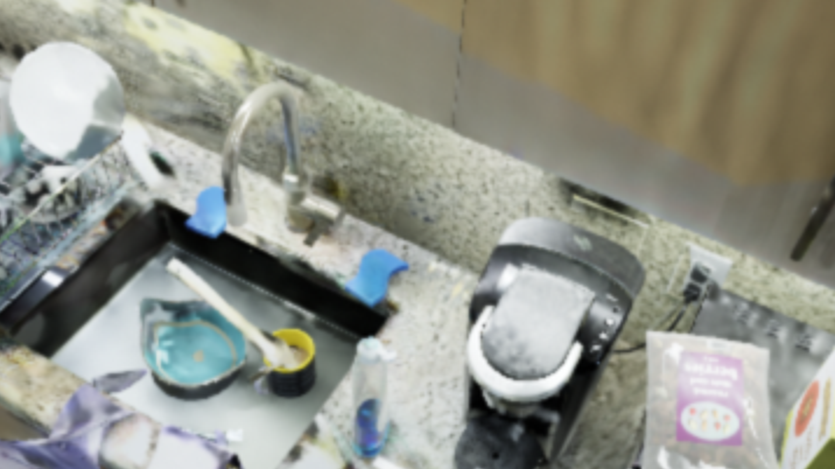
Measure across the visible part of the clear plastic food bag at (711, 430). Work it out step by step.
Real size ~ 13.5 cm
Opposite edges: (646, 432), (769, 430)
Size in pixels = sqrt((769 - 646)**2 + (432 - 430)**2) = 123 px
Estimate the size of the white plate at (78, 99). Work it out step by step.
Real size ~ 19.3 cm
Opposite edges: (67, 44), (67, 158)
Size in pixels = 158 - 44 = 114 px
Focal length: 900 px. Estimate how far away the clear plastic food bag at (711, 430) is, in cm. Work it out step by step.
Depth = focal length * real size / size in pixels = 900 * 13.5 / 123 = 98.8 cm
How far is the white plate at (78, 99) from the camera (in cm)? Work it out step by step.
Depth = focal length * real size / size in pixels = 900 * 19.3 / 114 = 152.4 cm
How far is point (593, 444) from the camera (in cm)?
135.8
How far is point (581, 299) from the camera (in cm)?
113.0
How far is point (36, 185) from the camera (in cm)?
146.6
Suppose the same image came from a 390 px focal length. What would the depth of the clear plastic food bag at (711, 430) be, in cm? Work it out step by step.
Depth = focal length * real size / size in pixels = 390 * 13.5 / 123 = 42.8 cm
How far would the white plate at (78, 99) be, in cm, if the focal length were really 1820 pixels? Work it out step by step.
Depth = focal length * real size / size in pixels = 1820 * 19.3 / 114 = 308.1 cm
